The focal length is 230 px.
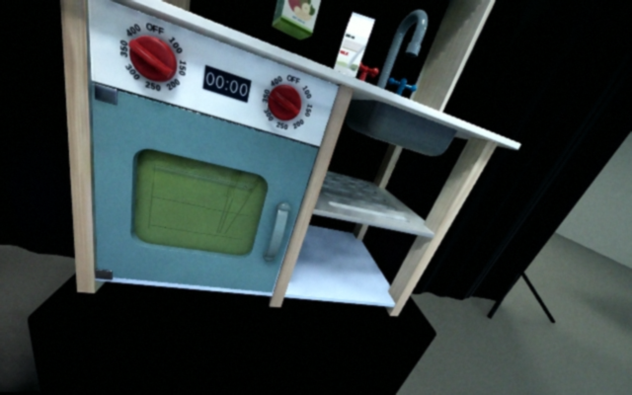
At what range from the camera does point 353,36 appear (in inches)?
13.63

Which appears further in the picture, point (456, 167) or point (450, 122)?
point (456, 167)

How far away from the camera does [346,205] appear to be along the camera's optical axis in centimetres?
39.5

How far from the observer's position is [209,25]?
0.216 meters

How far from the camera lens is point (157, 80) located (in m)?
0.234

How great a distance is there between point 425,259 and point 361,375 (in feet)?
0.906

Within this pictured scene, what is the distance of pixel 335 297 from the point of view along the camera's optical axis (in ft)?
1.371

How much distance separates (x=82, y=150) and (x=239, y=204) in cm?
17.7

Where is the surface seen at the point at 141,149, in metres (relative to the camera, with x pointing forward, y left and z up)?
(0.264, 0.201, 0.055)

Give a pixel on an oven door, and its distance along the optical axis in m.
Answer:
[167, 178], 0.290 m

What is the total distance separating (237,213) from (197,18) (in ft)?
0.726

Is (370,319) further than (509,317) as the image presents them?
No

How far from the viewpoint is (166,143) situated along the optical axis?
0.873 feet

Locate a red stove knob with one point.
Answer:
(156,68)

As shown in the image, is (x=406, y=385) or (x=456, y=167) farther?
(x=406, y=385)

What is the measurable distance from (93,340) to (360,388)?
48.2 centimetres

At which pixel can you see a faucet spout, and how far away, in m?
[412, 50], 0.397 m

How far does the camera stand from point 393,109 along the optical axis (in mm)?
315

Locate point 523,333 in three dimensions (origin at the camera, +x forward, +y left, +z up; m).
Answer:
(1.264, -1.150, -0.752)

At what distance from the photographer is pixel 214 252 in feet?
1.129

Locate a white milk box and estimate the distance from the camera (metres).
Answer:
(344,61), 0.358 metres
